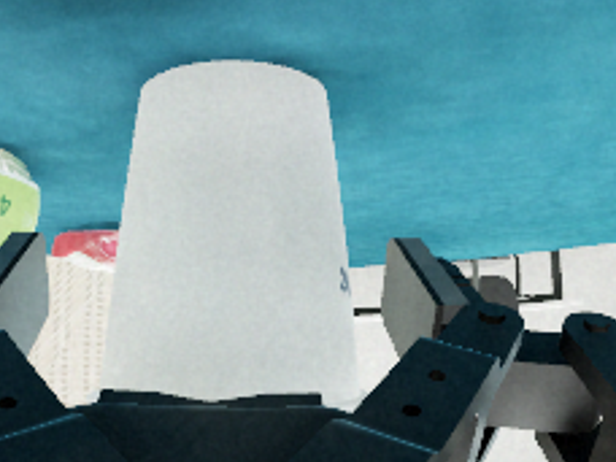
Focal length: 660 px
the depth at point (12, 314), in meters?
0.119 m
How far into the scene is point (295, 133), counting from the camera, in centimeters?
16.1 cm
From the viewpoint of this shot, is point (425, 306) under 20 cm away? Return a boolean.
True
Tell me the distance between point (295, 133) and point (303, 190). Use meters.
0.015 m
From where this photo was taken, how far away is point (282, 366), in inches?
5.7 in
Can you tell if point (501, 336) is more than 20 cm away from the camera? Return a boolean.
False
